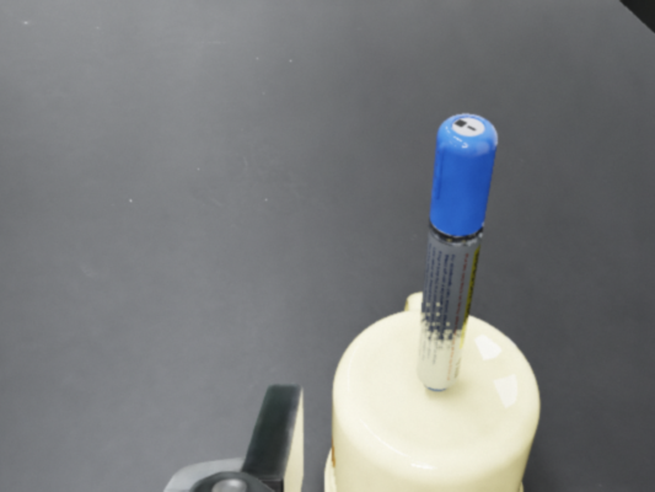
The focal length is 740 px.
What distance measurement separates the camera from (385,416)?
295 millimetres

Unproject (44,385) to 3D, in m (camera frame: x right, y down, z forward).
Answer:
(-0.157, 0.077, 0.414)

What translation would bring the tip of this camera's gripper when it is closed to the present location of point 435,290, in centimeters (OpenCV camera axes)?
(-0.1, -1.9, 9.1)

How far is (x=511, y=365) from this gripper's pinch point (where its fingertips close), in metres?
0.149

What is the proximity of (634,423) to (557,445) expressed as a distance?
45mm

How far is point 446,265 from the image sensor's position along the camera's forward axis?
0.245 metres

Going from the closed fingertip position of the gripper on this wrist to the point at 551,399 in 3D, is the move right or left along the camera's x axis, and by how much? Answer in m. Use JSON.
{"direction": "right", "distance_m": 0.083}

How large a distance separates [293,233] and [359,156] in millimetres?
95

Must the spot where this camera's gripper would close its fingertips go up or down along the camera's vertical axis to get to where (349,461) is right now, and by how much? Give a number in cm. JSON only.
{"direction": "down", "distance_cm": 5.4}

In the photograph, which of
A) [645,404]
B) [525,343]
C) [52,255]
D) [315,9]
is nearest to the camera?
[645,404]

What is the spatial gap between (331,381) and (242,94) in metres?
0.302

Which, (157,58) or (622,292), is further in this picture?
(157,58)

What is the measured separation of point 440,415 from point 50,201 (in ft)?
1.147

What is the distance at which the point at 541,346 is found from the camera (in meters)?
0.422

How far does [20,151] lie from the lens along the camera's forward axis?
0.570m

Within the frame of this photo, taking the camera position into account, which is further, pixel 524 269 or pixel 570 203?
pixel 570 203

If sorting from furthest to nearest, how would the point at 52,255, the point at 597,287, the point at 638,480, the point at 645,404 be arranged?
the point at 52,255
the point at 597,287
the point at 645,404
the point at 638,480

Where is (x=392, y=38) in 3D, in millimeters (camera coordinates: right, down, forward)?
(60, -192, 681)

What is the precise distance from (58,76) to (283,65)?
19.5 centimetres

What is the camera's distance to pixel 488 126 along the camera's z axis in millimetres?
216

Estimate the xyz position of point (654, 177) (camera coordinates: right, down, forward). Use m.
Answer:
(0.237, -0.049, 0.528)

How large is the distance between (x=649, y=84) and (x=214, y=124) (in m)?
0.365

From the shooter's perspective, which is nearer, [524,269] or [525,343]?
[525,343]

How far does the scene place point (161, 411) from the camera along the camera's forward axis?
0.399 meters

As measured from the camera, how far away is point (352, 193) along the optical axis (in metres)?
0.524

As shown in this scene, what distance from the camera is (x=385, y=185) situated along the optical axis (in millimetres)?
530

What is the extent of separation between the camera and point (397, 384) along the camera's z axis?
0.306 m
